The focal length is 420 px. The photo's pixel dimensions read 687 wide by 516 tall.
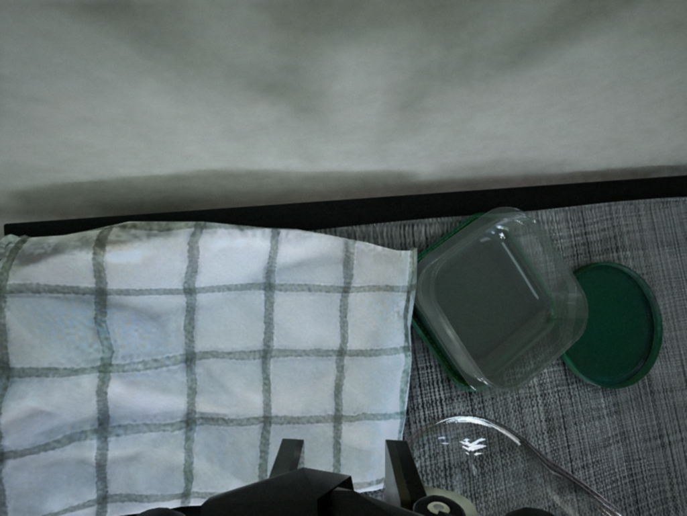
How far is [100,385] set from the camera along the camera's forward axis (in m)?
0.19

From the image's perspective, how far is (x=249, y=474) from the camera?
0.22 m

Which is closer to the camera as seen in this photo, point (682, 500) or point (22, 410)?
point (22, 410)

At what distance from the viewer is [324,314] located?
0.23 meters

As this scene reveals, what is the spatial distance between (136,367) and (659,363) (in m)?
0.34

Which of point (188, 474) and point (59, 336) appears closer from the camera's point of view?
point (59, 336)

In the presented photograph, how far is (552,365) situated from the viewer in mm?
281

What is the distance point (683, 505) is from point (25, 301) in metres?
0.42

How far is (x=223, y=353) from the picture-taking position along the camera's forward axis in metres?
0.22

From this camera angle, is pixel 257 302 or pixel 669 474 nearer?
pixel 257 302

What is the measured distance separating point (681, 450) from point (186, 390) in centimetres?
33.6

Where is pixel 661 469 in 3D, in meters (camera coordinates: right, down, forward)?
(0.220, 0.146, 0.292)

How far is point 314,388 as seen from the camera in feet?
0.75

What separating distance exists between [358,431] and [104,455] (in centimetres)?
12.6

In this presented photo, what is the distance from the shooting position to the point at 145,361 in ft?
0.66

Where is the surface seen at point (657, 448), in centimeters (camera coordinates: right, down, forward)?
(21.8, 13.2, 29.3)

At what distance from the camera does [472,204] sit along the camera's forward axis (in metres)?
0.28
